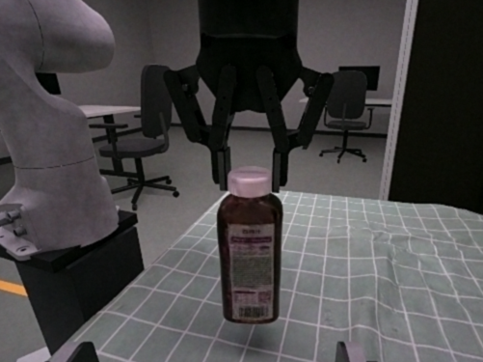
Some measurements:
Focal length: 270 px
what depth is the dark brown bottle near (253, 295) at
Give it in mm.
Looks like 264 mm.
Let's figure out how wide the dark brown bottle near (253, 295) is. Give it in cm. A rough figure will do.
Somewhere near 6 cm.
